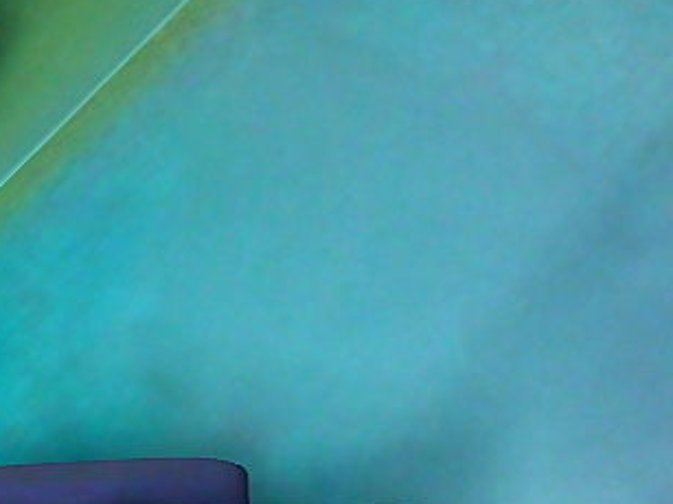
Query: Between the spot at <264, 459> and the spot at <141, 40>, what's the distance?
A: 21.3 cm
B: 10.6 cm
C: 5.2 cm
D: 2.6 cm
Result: B: 10.6 cm
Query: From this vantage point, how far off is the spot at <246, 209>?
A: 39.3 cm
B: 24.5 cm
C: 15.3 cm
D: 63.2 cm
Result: B: 24.5 cm
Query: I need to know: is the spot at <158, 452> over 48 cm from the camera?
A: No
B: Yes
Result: A: No
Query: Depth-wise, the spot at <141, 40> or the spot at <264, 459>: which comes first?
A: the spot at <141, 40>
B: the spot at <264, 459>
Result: B: the spot at <264, 459>
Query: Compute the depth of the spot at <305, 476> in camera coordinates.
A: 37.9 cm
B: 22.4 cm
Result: B: 22.4 cm
